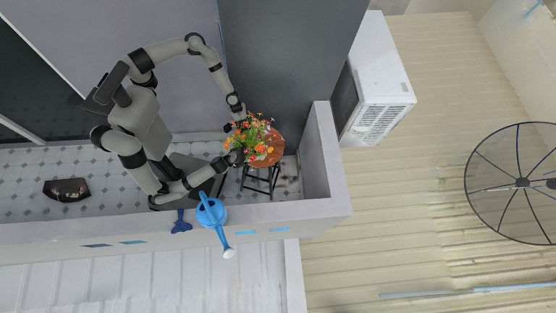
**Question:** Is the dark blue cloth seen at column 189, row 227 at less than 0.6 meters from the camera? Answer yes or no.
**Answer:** No

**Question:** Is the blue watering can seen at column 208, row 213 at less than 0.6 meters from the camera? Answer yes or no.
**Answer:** No

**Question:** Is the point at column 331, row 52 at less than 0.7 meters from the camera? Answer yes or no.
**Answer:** No

